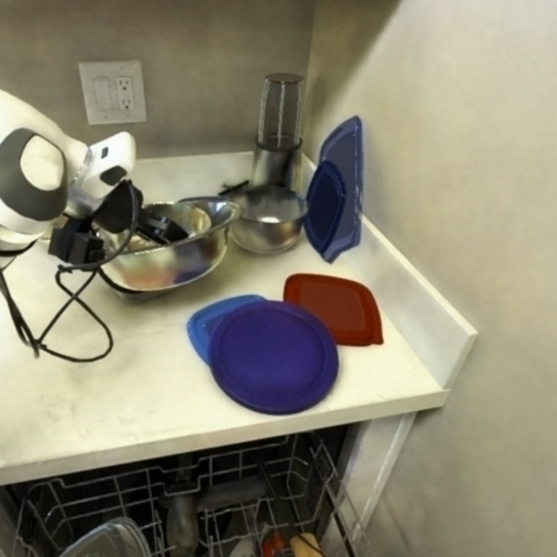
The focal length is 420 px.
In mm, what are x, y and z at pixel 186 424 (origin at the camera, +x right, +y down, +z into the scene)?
(-123, 188, 542)

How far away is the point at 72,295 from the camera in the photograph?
1.659ft

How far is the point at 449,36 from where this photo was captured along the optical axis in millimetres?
548

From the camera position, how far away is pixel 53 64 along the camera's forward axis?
0.764 meters

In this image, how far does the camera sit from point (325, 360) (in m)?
0.624

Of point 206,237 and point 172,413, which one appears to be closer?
point 172,413

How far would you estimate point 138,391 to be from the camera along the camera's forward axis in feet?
1.870

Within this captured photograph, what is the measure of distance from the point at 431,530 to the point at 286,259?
0.509 metres

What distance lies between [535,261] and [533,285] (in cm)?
2.6

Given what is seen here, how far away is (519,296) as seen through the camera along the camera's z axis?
513mm

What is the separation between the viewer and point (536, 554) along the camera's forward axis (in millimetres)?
547

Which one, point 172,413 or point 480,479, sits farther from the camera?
point 480,479

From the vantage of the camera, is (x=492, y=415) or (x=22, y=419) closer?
(x=22, y=419)

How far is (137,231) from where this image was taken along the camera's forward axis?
57.9cm

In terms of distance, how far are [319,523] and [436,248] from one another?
2.353ft

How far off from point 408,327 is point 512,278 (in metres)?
0.199

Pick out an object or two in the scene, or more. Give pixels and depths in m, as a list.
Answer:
- large steel mixing bowl (186,252): 0.596 m
- blue round lid (258,374): 0.597 m
- dish rack (185,537): 0.728 m
- blender cup (280,108): 0.839 m

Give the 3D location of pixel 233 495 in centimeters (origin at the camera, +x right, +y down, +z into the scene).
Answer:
(-9.1, 40.6, 80.6)
